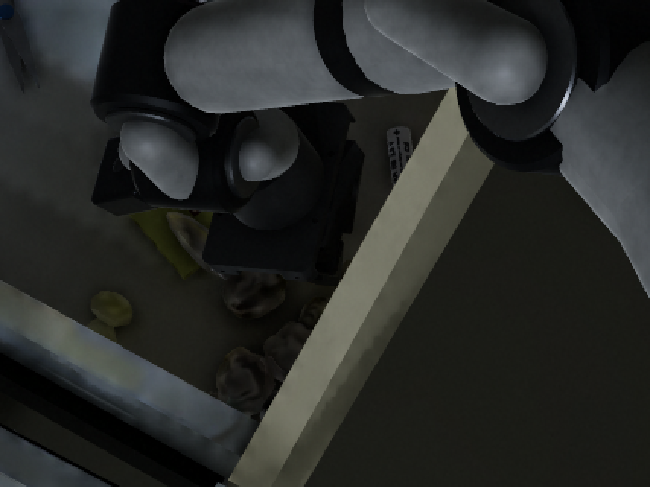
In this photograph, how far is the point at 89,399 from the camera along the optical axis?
1.380 m

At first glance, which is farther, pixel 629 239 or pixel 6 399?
pixel 6 399

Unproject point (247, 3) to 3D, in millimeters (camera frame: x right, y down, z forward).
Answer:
(-36, -111, 1171)

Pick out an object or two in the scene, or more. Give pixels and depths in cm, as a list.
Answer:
- blue scissors [6,28]: 154.4 cm

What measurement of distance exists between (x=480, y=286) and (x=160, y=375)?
1117 millimetres

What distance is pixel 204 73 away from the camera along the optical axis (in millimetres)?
1192

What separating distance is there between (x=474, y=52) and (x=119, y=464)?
1.406m

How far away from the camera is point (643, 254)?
38.05 inches

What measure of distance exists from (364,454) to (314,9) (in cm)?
127.5

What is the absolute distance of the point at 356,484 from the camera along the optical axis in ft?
7.716

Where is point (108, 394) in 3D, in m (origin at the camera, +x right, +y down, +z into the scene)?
(-0.115, 0.080, 1.345)

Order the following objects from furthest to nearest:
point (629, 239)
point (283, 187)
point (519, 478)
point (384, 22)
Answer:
point (519, 478) → point (283, 187) → point (384, 22) → point (629, 239)

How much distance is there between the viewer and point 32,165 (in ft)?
4.997

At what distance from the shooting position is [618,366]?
7.839ft

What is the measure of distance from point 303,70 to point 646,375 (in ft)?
4.271

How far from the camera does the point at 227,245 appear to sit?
4.550ft

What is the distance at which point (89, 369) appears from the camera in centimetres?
132.3

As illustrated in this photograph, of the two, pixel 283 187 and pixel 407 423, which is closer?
pixel 283 187
